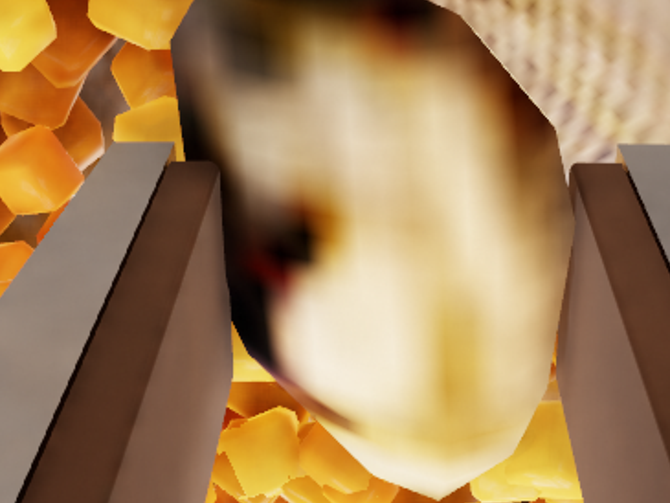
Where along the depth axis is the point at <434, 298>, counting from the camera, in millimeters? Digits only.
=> 77
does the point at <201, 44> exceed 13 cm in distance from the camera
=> no
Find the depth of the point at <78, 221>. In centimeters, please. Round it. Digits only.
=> 7
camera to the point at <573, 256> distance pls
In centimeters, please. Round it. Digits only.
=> 8
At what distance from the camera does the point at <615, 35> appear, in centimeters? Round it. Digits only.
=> 11
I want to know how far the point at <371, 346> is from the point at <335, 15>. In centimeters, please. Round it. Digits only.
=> 2
